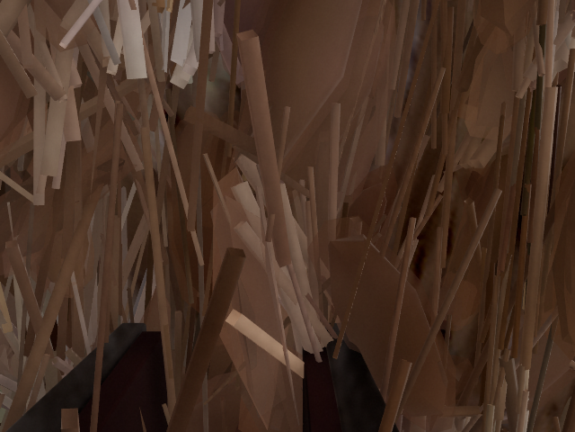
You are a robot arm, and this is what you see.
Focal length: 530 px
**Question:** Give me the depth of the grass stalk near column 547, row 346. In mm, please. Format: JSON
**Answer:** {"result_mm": 74}

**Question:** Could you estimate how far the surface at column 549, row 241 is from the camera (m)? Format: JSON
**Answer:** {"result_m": 0.073}

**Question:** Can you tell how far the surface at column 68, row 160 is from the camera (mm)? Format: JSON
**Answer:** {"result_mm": 66}

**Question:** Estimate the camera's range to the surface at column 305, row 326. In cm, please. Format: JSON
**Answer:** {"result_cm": 6.6}

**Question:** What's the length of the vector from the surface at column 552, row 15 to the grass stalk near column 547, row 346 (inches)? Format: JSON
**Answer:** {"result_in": 1.7}

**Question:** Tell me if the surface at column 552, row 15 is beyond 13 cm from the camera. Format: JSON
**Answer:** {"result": false}

